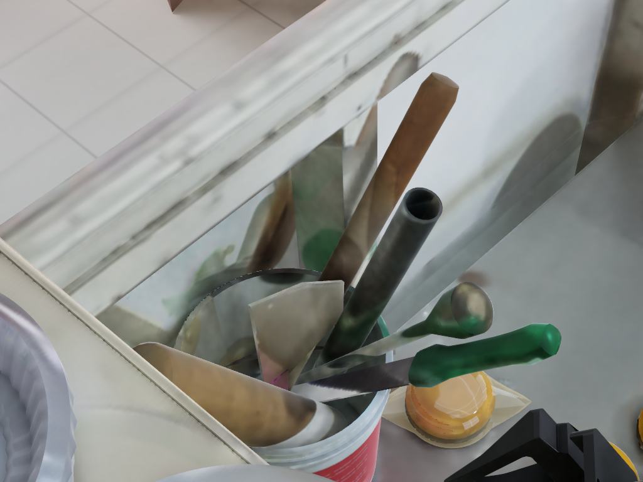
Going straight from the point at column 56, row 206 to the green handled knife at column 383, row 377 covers 306 mm.
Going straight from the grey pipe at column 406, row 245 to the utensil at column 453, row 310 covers 59 mm.
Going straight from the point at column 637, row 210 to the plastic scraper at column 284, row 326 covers 524 mm.
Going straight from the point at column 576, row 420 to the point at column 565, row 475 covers 454 mm.
